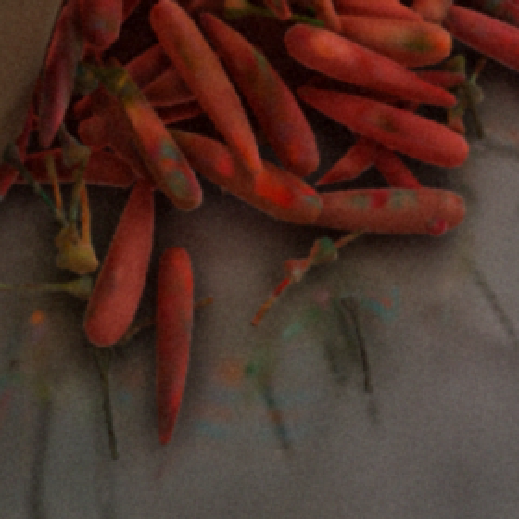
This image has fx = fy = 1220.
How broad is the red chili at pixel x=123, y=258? 1.2 centimeters
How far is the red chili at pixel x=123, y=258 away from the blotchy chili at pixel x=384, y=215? 7.8 centimeters
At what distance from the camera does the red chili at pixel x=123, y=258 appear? 34.2 centimeters
